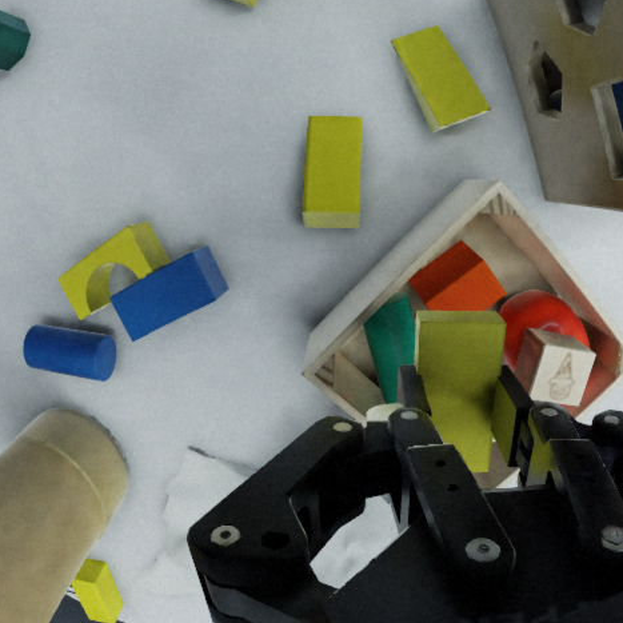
depth of the tan water bottle located at (11, 587): 17.7 centimeters
deeper of the yellow block located at (430, 63) and the blue cylinder block located at (100, 364): The blue cylinder block
the blue cylinder block located at (100, 364) / the blue long block located at (164, 290) distance: 7.1 centimeters
